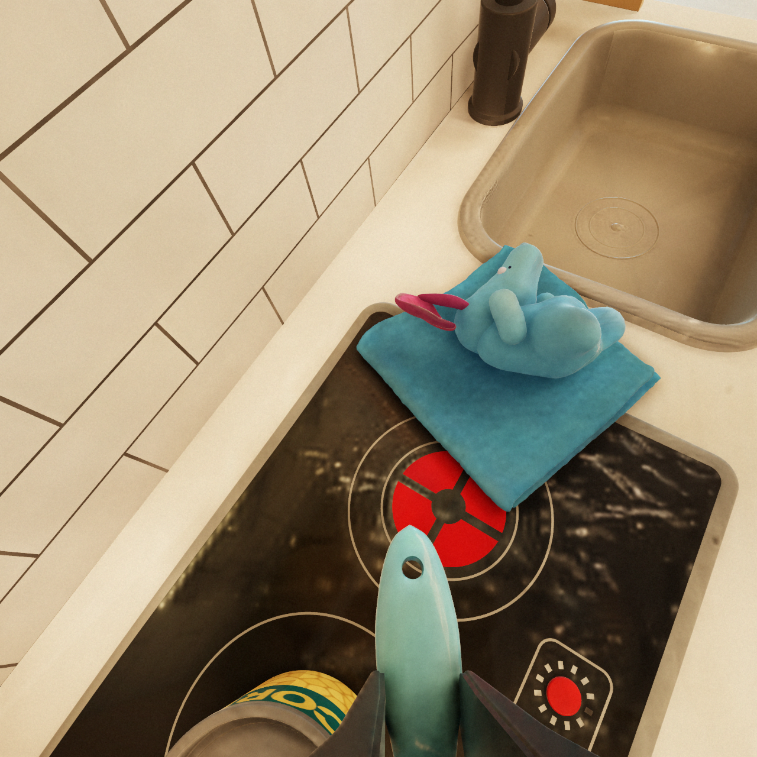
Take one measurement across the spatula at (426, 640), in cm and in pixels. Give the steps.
True span ≈ 2.0 cm
Endpoints: (375, 644), (459, 639)
Span in pixels = √((459 − 375)² + (644 − 639)²) = 84 px
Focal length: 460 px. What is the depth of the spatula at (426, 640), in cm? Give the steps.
Depth = focal length × true span ÷ span in pixels = 460 × 2.0 ÷ 84 = 11.0 cm
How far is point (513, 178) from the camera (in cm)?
31.0
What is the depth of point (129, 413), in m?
0.191
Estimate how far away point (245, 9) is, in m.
0.153
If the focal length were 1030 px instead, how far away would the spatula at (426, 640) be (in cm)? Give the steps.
Depth = focal length × true span ÷ span in pixels = 1030 × 2.0 ÷ 84 = 24.5 cm
